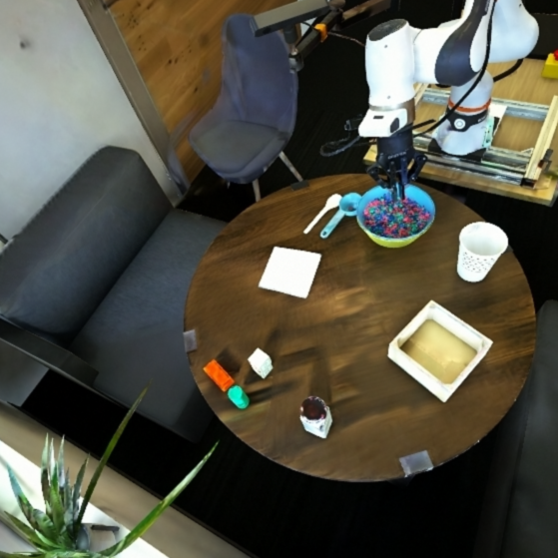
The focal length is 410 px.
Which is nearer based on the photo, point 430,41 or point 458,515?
point 430,41

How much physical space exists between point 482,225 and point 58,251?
1.529 meters

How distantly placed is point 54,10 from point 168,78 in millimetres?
737

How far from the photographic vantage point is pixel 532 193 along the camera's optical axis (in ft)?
4.151

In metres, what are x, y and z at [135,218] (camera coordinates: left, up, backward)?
(0.689, 0.292, -1.940)

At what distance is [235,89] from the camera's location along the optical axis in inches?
91.55

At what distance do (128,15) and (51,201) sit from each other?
100.1 cm

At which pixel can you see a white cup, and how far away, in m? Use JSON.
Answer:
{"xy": [484, 238], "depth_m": 0.868}

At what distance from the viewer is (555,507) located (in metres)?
1.175

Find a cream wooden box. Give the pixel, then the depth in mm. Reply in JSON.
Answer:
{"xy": [445, 357], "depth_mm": 815}

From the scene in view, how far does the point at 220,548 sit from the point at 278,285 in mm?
948

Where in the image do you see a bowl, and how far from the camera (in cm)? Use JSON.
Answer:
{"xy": [422, 201], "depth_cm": 97.1}

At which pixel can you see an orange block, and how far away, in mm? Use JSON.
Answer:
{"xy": [226, 383], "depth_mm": 844}

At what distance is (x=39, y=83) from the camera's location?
5.463 ft

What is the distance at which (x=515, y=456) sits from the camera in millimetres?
1291

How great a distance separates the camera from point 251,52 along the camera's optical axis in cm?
233.0

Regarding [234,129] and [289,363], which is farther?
[234,129]

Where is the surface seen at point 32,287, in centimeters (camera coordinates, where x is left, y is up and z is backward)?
(95.8, -3.5, -157.4)

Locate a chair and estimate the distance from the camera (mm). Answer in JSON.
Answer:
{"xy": [252, 139], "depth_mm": 2264}

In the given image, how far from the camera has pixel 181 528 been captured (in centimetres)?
131.0

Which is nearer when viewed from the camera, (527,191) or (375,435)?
(375,435)

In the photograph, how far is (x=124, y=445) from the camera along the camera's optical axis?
1.892 metres
